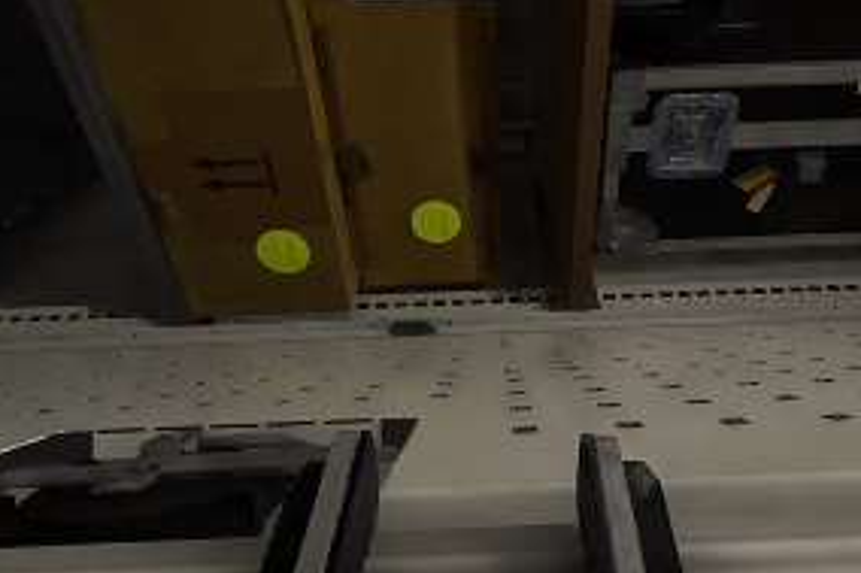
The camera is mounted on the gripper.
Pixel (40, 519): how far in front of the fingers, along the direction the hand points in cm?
1.0 centimeters ahead.
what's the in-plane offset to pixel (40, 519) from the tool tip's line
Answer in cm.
Correction is 11.5 centimeters left and 4.0 centimeters down.
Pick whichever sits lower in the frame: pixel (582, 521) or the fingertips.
In the frame, pixel (582, 521) appears lower than the fingertips.
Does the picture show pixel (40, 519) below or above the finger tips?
Pixel (40, 519) appears below the finger tips in the picture.
